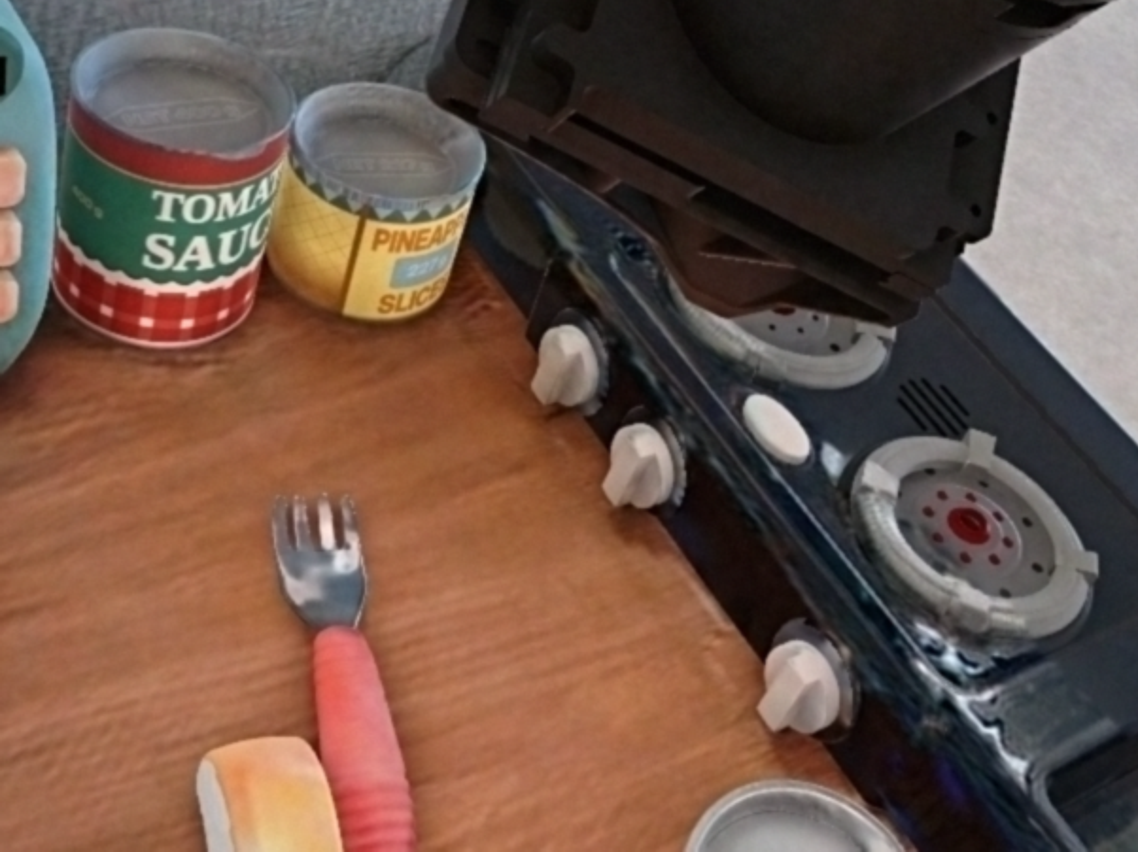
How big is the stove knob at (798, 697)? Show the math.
Physical size ~ 2.9 cm
Endpoints: (796, 730), (802, 640)
Apparent size = sqrt((802 - 796)**2 + (730 - 640)**2) = 90 px
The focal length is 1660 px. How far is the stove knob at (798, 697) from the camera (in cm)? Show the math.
Distance from the camera = focal length * physical size / apparent size = 1660 * 2.9 / 90 = 53.5 cm
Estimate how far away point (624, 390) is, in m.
0.561
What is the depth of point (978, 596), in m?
0.514
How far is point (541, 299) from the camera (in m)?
0.591
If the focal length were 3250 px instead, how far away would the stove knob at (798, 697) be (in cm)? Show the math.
Distance from the camera = focal length * physical size / apparent size = 3250 * 2.9 / 90 = 104.7 cm
